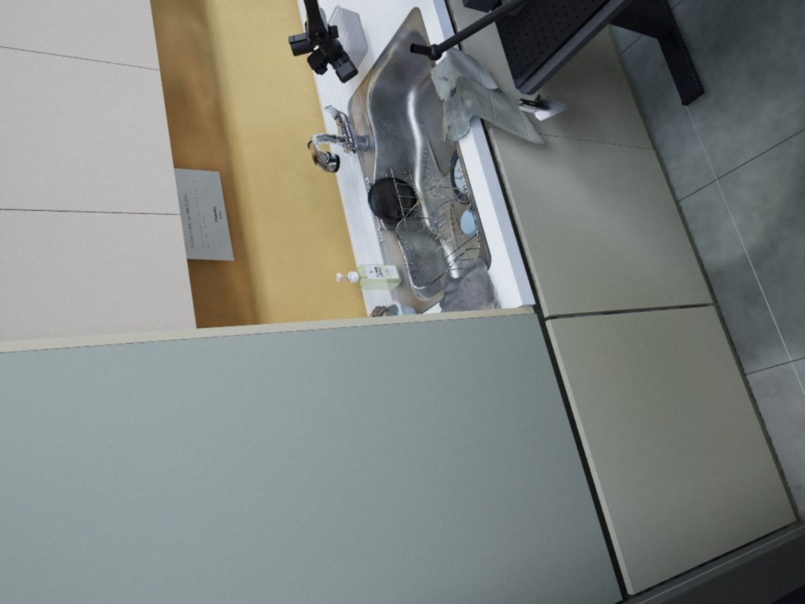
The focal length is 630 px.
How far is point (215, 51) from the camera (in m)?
2.099
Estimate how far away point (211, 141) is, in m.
1.967
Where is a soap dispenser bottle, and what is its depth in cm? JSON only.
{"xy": [381, 276], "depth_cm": 191.9}
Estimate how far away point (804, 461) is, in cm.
179.4
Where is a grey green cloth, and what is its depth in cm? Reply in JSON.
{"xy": [474, 99], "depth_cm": 165.5}
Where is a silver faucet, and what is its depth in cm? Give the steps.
Location: (343, 131)
Opposite edges: (336, 129), (364, 151)
Span in pixels = √((364 − 336)² + (151 − 129)²) = 36 px
Real span ≈ 11.5 cm
Depth = focal length × real span / span in pixels = 630 × 11.5 / 36 = 201.2 cm
